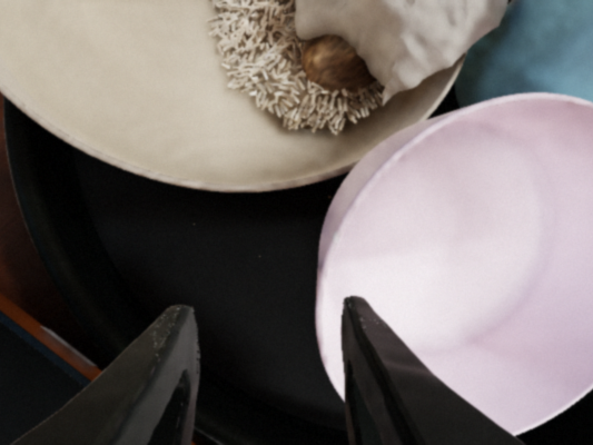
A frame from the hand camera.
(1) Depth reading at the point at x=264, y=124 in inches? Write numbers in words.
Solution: eight inches
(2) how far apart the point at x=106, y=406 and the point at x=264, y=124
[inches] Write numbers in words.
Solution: six inches
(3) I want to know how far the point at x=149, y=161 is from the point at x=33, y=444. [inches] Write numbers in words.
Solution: five inches
